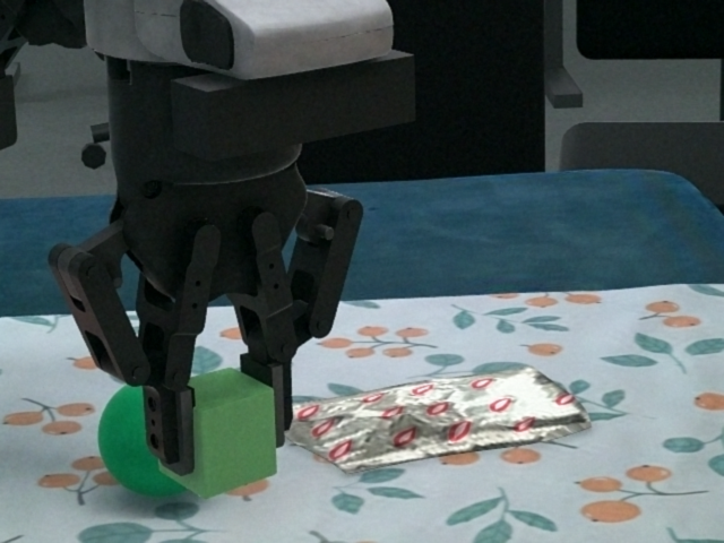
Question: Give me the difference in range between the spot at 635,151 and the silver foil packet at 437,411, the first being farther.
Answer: Roughly 1576 millimetres.

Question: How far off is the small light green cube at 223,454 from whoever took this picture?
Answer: Roughly 848 millimetres.

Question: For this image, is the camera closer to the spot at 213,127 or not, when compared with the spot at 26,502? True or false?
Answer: True.

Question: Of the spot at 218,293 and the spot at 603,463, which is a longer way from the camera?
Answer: The spot at 603,463.

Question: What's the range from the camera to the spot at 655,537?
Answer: Roughly 1013 millimetres.

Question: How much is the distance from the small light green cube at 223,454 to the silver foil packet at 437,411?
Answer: Roughly 323 millimetres.

